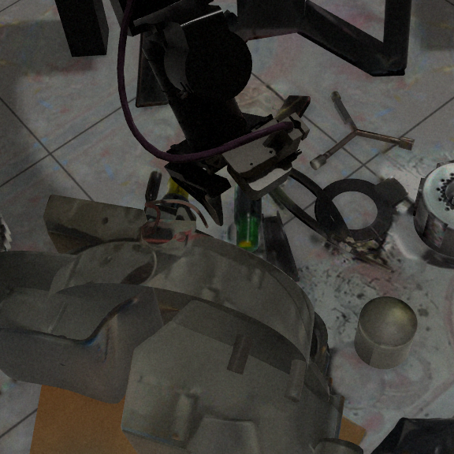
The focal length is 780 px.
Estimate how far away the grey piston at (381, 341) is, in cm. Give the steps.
Real size ~ 8.2 cm
Opposite edges: (373, 367), (396, 298)
Apparent size = sqrt((396 - 373)**2 + (367 - 298)**2) = 73 px
Depth = focal length * real size / apparent size = 780 * 8.2 / 73 = 87.6 cm
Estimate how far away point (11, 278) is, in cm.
70.1
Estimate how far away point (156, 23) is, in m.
0.638
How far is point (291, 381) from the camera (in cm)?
69.9
